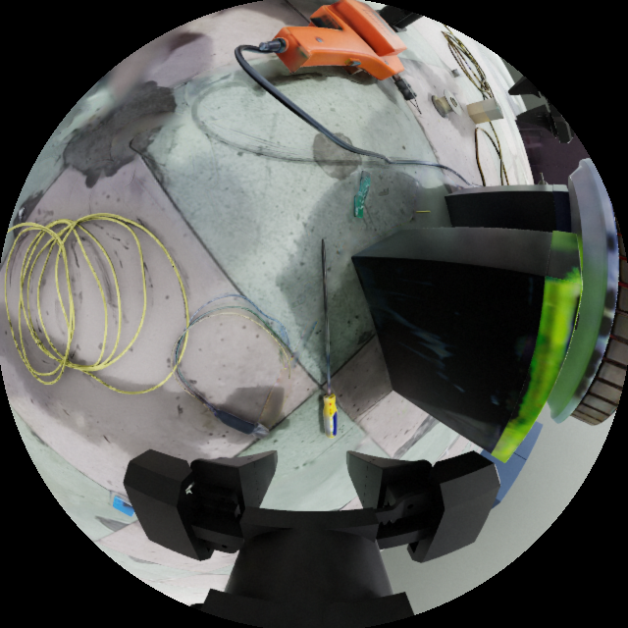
the green-topped black battery at <431, 309> camera depth - 5.2in
the orange soldering gun at <403, 88> range from camera - 5.5in
camera range to pixel <427, 490> - 2.6in
pixel <138, 218> z-depth - 4.1in
